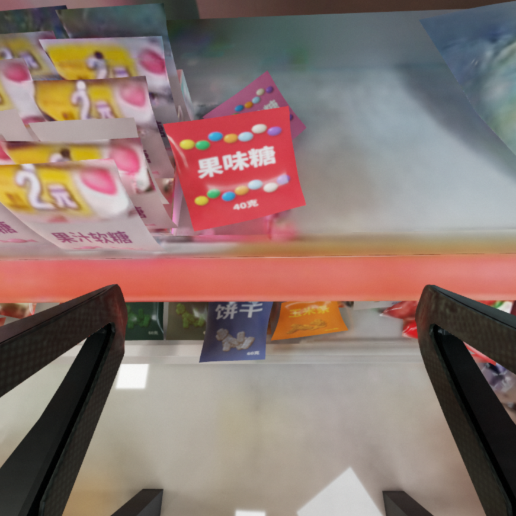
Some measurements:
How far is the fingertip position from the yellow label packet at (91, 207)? 145 mm
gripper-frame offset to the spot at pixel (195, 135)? left: 50 mm, up: 31 mm and forward: 146 mm
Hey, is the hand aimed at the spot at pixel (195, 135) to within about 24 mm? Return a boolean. false
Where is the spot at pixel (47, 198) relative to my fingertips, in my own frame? left: 132 mm, up: 2 mm and forward: 91 mm
